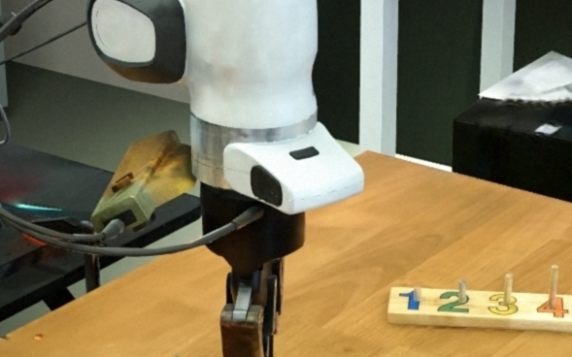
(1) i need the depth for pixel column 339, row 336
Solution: Its depth is about 1.43 m.
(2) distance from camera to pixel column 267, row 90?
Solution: 1.06 m, roughly.
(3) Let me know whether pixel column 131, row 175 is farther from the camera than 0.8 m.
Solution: yes
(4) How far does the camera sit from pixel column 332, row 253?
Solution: About 1.59 m from the camera.
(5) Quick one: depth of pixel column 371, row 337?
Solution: Approximately 1.43 m.
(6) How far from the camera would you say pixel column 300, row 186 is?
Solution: Around 1.04 m.
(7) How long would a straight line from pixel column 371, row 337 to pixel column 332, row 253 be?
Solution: That's roughly 0.18 m.
